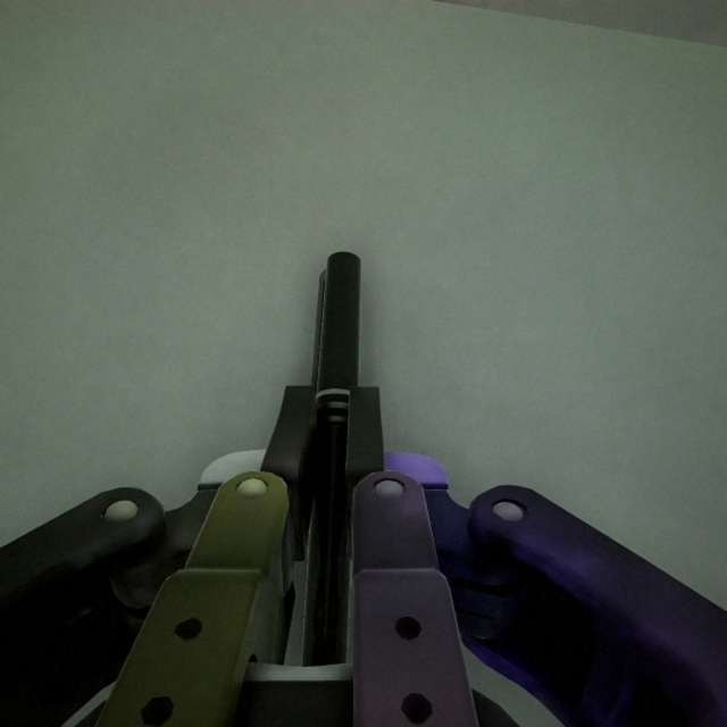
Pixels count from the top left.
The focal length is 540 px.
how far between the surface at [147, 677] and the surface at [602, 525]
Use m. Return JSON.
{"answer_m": 0.127}
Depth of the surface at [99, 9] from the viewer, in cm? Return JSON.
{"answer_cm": 24.6}
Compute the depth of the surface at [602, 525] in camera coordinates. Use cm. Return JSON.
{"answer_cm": 14.6}
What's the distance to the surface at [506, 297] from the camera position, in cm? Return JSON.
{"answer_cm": 17.8}
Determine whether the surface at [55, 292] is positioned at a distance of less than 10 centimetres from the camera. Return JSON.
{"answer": false}
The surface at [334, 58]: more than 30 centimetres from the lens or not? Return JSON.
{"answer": false}
